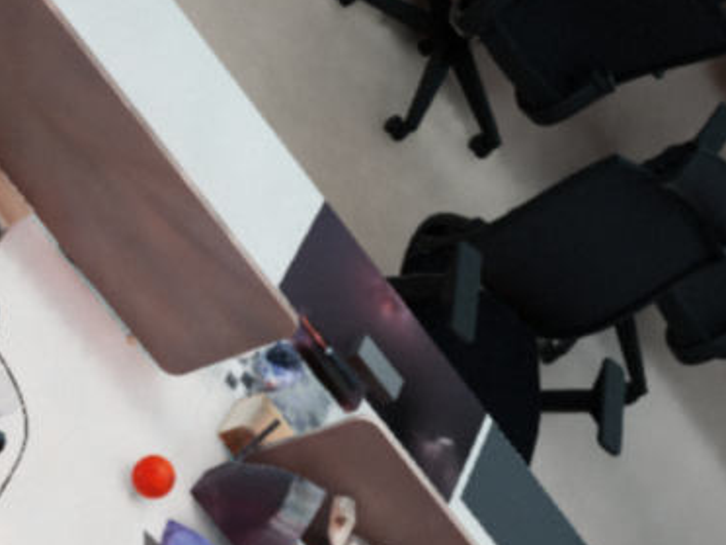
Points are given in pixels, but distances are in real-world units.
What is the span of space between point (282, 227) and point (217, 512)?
70.2cm

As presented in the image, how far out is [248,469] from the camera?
470.4 centimetres

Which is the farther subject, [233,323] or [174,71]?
[174,71]

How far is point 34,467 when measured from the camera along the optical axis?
14.459 ft

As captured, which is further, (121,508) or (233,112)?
(233,112)

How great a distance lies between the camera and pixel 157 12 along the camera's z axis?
5.038 m

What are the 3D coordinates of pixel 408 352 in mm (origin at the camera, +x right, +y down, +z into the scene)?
(93, 163, 5352)

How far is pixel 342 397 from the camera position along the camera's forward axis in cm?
509.9

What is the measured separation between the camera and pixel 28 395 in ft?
14.592

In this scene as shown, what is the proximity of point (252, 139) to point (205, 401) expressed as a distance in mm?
611

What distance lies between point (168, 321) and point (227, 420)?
287 mm

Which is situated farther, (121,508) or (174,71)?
(174,71)

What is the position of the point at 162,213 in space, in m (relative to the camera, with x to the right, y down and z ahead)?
(-0.340, -0.100, 4.462)

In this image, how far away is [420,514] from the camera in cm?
472.7

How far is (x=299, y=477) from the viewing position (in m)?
4.679

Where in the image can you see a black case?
[346, 395]

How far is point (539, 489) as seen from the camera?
5.579 metres

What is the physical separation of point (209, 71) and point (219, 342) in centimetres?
72.0

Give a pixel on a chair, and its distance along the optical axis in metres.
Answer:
[459,325], 5.771 metres

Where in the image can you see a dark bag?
(264,506)
